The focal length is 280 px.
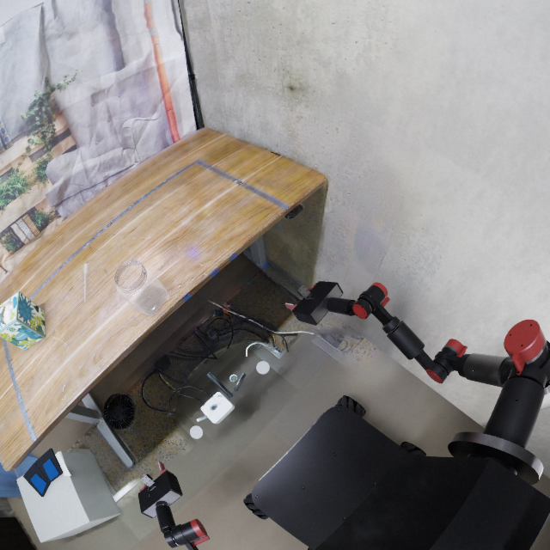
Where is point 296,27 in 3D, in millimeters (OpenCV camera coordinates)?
(63, -714, 579)

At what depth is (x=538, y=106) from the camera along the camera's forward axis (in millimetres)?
310

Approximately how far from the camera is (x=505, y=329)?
715 mm

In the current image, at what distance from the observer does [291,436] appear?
4.024 ft

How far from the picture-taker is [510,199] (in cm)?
49.8

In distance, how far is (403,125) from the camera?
0.604 meters

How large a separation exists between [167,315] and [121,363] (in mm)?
1112

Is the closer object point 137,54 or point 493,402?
point 137,54

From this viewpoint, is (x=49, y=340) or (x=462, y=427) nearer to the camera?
(x=49, y=340)

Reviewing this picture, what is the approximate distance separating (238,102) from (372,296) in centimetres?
90.4

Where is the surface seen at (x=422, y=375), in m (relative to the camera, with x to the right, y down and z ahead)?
(0.793, 0.543, 1.285)

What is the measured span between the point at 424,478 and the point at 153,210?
3.376 feet

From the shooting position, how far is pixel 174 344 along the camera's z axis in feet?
5.034

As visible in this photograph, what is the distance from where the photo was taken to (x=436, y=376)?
0.605 meters

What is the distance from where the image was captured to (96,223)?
35.37 inches

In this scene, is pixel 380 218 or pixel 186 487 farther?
pixel 186 487

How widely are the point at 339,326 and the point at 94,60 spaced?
1.733m
